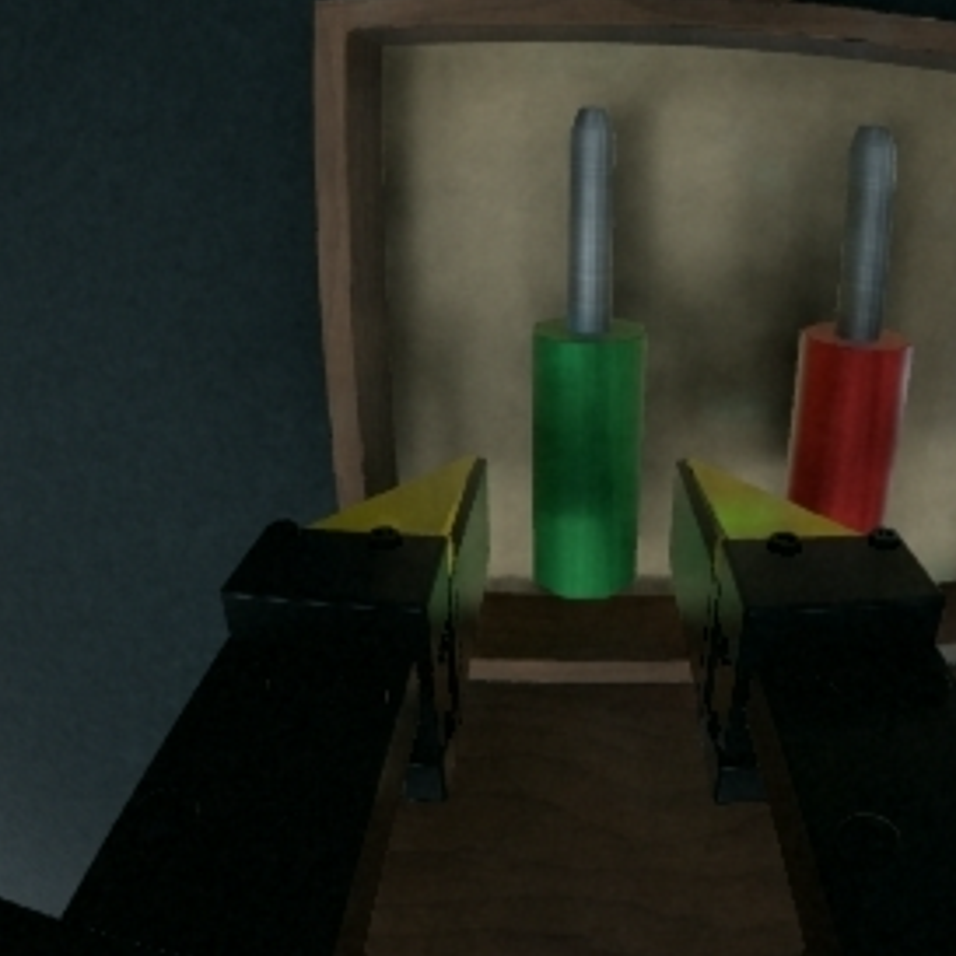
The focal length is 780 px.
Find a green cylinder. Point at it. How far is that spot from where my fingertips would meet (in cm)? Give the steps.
Where the fingertips would meet: pixel (574, 510), depth ~ 12.4 cm
Green cylinder: pixel (607, 400), depth ~ 11.9 cm
Forward = object depth - fingertip depth = 11.9 - 12.4 = -0.5 cm
Right of the fingertips ~ 0.5 cm
Down from the fingertips ~ -1.8 cm
Straight-line distance = sqrt(forward**2 + right**2 + down**2) = sqrt((-0.5)**2 + 0.5**2 + (-1.8)**2) = 1.9 cm
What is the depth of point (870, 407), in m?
0.119
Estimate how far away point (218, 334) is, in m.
0.140
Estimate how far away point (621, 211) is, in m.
0.129
